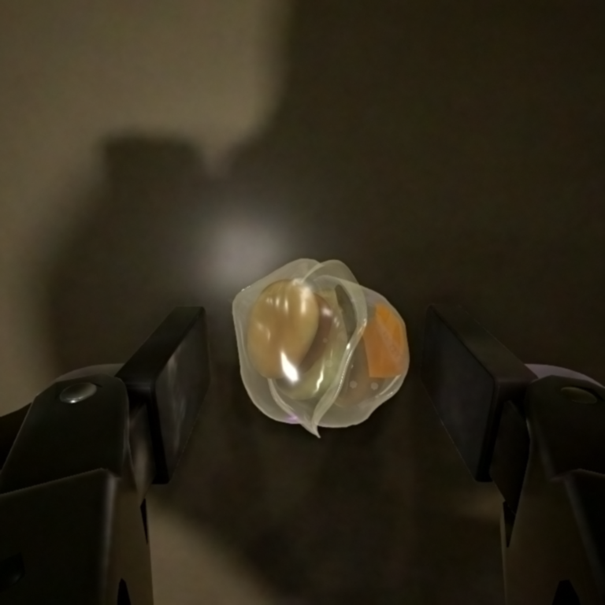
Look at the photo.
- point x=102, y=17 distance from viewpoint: 9.0 cm.
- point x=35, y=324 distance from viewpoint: 11.8 cm.
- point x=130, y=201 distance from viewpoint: 10.5 cm.
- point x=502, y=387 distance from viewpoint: 6.2 cm.
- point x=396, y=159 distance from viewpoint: 10.0 cm.
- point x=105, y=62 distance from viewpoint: 9.3 cm.
